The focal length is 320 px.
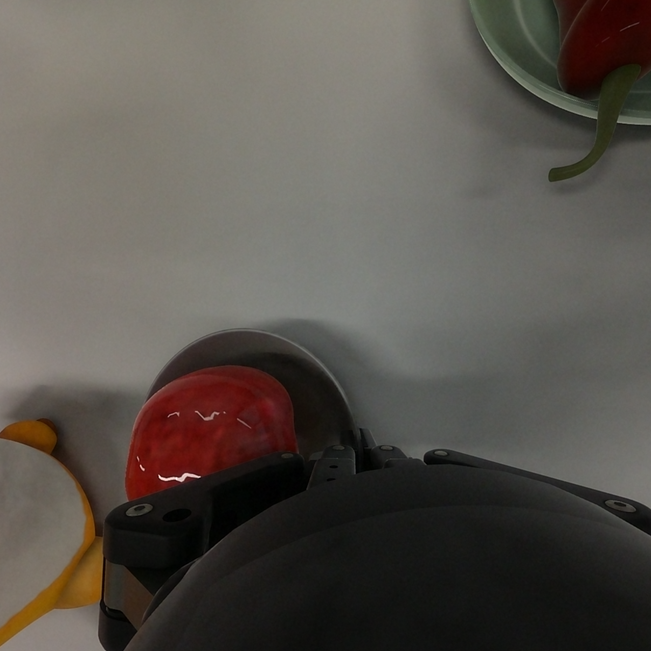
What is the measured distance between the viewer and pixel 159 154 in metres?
0.238

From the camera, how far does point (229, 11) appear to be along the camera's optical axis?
23.2 centimetres

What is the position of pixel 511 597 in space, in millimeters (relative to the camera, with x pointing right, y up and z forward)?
(9, -13, 15)

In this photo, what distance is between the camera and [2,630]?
0.526ft

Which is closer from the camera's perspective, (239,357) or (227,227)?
(239,357)

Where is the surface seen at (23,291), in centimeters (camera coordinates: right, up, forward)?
(-24.4, 2.7, 26.3)

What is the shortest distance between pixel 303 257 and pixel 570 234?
0.149 meters

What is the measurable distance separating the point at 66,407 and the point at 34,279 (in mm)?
108

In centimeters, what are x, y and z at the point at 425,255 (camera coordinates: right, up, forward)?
(5.9, 4.1, 18.4)

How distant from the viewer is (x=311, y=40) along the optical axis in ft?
0.698

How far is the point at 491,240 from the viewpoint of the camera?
17.5 centimetres

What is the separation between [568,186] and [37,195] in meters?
0.382

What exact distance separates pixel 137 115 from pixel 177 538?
0.295 meters

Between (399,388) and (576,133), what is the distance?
0.552 ft

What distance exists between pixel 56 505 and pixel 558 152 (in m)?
0.346

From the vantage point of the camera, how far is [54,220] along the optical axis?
0.260m

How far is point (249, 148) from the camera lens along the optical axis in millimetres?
219

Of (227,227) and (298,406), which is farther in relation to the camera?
(227,227)

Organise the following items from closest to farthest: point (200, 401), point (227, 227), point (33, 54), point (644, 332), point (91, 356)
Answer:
point (200, 401) < point (644, 332) < point (227, 227) < point (91, 356) < point (33, 54)

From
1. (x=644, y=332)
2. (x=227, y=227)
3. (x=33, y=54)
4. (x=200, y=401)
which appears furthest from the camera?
(x=33, y=54)

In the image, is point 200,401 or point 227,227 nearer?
point 200,401

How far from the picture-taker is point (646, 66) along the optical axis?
0.427 feet

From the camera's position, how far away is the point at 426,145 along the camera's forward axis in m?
0.188
